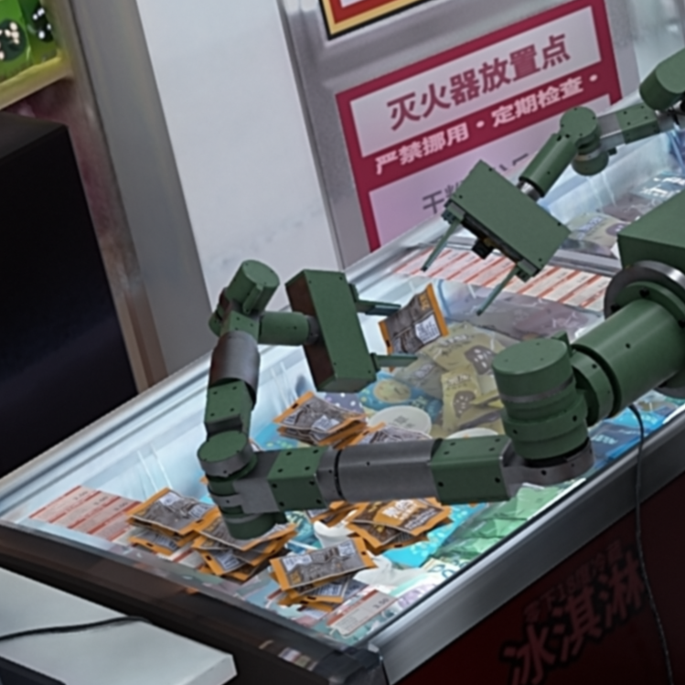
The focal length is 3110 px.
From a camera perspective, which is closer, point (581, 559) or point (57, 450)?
point (581, 559)

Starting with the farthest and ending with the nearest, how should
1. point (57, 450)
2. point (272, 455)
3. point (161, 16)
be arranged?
point (161, 16)
point (57, 450)
point (272, 455)

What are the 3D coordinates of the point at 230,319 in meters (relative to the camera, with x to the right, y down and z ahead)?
(-0.136, -0.028, 3.753)

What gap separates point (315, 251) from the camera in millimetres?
5623

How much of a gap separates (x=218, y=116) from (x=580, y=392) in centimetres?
217.3

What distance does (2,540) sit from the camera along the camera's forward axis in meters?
4.004

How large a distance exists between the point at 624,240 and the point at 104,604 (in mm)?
821

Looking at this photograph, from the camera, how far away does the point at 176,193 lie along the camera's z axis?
18.256 ft

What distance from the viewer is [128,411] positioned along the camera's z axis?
431.9 centimetres

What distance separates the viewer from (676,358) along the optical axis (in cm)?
345.1

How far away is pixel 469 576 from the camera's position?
371.8cm

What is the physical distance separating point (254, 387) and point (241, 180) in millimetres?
1905

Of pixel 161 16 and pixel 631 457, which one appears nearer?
pixel 631 457

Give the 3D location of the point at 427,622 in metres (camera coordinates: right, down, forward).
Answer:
(0.100, 0.329, 3.667)

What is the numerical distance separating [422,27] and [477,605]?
6.737 feet

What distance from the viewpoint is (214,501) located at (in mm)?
3555

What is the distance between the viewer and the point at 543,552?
378.8 cm
